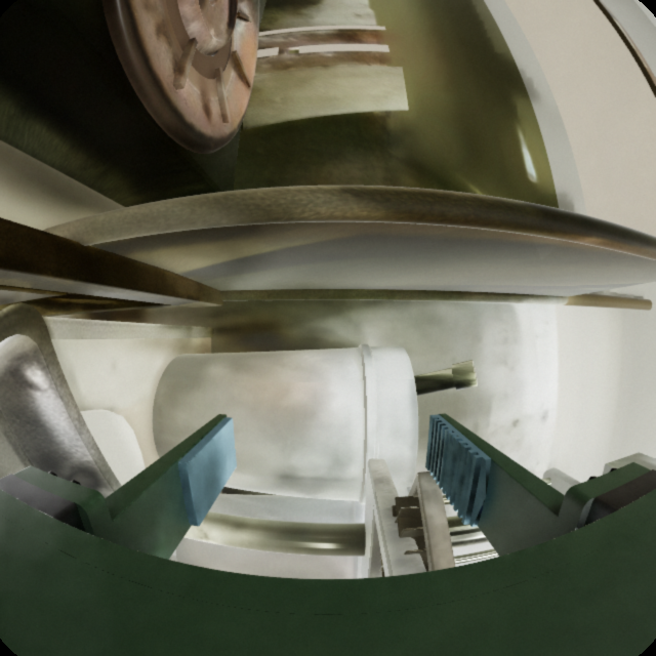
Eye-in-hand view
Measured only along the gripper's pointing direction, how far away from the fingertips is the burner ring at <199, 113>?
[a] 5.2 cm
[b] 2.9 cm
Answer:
a
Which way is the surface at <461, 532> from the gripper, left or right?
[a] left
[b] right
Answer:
b
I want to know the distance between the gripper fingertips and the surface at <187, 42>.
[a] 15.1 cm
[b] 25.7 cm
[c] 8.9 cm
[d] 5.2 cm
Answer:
b
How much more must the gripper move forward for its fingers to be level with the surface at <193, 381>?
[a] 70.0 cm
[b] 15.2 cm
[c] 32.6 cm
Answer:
b
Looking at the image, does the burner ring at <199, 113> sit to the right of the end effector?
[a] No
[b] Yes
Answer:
a
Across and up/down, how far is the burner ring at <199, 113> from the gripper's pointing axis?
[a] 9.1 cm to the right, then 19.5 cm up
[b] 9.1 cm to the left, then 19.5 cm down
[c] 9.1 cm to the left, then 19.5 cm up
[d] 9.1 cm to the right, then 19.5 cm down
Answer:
c
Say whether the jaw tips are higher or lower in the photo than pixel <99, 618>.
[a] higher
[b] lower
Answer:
a
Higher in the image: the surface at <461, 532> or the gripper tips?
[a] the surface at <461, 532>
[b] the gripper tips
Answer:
b
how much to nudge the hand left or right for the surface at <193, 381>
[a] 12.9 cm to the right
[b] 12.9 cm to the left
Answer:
b
